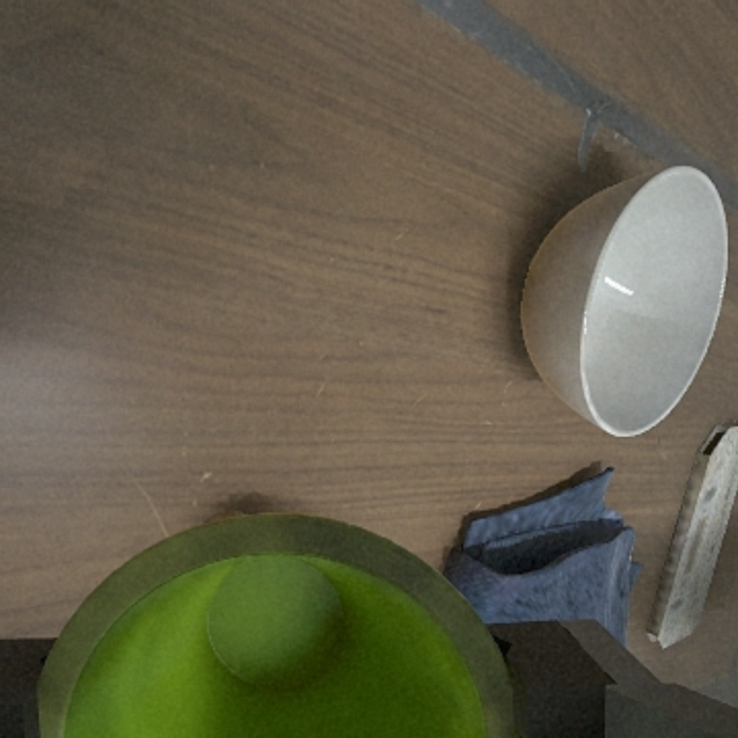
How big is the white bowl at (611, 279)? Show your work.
Actual size ≈ 13.7 cm
Opposite edges: (559, 398), (707, 177)
Size in pixels = √((707 - 559)² + (398 - 177)²) = 266 px
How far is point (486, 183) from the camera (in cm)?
32.6
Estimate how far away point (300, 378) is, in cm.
28.6
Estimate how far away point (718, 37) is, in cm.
42.0
